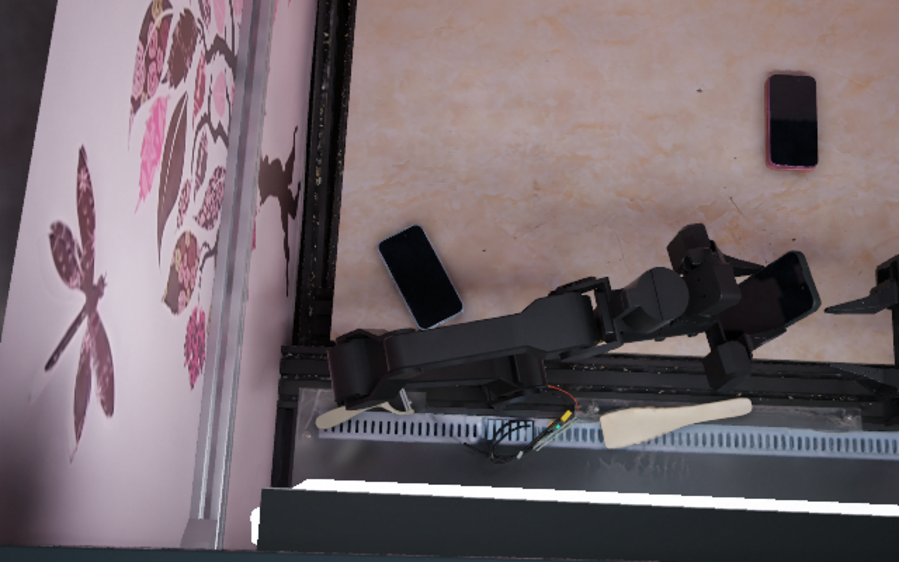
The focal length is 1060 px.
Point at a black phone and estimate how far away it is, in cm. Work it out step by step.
Pixel: (410, 271)
Endpoints: (397, 233), (443, 320)
Size in the image = √((443 - 397)² + (320 - 233)²) = 98 px
True size ≈ 14.5 cm
Depth = focal length · true size / size in the image = 1060 · 14.5 / 98 = 156.8 cm
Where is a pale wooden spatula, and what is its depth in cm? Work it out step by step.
Pixel: (625, 430)
Endpoints: (602, 432), (751, 403)
Size in the image = √((751 - 602)² + (432 - 403)²) = 152 px
True size ≈ 21.4 cm
Depth = focal length · true size / size in the image = 1060 · 21.4 / 152 = 149.2 cm
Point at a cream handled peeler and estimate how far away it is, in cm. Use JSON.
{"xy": [329, 417], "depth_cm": 147.7}
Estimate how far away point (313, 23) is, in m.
1.705
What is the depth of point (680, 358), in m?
1.525
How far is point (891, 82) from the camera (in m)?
1.619
